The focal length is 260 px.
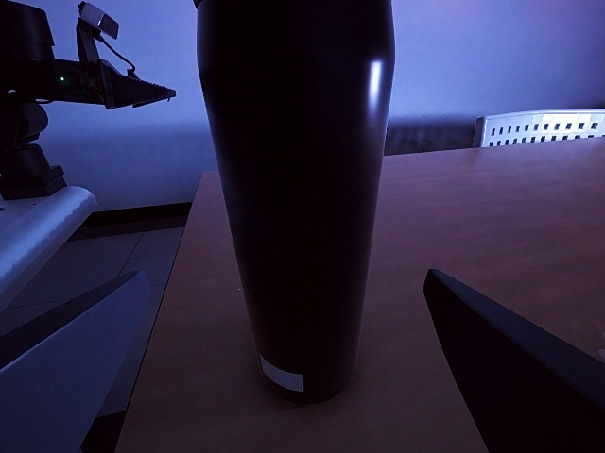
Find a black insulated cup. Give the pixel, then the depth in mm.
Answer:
[287, 193], 81 mm

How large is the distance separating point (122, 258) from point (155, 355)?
65.37 inches

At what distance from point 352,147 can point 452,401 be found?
15.8 centimetres

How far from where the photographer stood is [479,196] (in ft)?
1.260

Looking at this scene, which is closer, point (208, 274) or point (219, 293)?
point (219, 293)

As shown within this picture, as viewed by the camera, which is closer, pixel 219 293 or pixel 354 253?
pixel 354 253

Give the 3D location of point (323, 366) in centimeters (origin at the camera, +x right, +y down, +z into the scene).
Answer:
(1.1, 7.0, 12.9)

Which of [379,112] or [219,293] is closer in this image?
[379,112]

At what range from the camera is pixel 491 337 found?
5.6cm

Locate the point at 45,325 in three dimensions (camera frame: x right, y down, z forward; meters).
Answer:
(-0.054, 0.021, 0.055)

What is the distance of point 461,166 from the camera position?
50.6cm

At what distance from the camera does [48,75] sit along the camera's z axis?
0.365 m

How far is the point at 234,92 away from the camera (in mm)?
70

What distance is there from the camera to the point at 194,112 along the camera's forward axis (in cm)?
165.6

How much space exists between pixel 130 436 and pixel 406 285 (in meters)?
0.212

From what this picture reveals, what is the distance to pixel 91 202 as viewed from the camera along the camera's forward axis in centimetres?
47.1

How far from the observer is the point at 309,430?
0.137m
